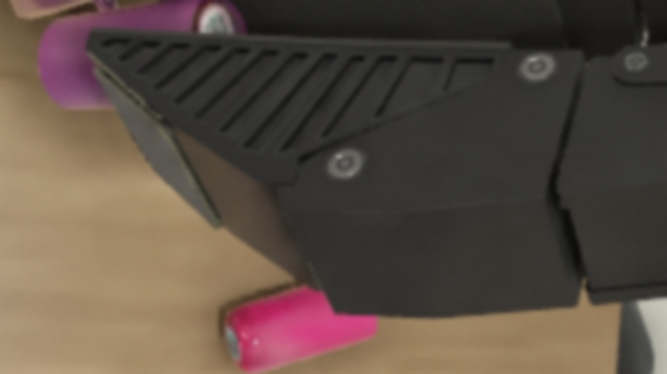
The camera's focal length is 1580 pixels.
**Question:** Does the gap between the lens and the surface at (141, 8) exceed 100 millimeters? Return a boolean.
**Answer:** True

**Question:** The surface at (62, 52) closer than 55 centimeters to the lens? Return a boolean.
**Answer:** True

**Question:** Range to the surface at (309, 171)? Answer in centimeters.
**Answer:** 20.6 centimeters.

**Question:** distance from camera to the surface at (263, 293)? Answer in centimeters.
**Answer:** 40.6 centimeters.

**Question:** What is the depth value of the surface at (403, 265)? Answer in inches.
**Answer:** 8.1 inches.

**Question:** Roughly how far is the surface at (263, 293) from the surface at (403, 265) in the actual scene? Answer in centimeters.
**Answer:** 20.2 centimeters.

